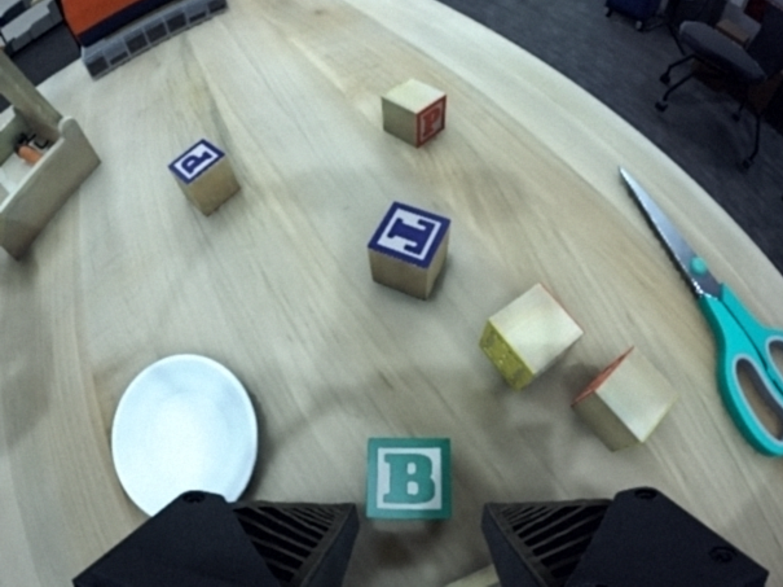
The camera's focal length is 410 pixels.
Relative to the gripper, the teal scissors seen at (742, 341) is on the right.
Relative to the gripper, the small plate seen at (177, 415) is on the left.
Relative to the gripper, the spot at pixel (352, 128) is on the left.
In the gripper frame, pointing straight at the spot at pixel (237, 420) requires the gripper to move up.
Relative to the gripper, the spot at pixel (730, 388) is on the right.
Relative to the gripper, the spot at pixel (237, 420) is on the left.
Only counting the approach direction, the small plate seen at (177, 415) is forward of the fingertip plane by 2.7 centimetres.
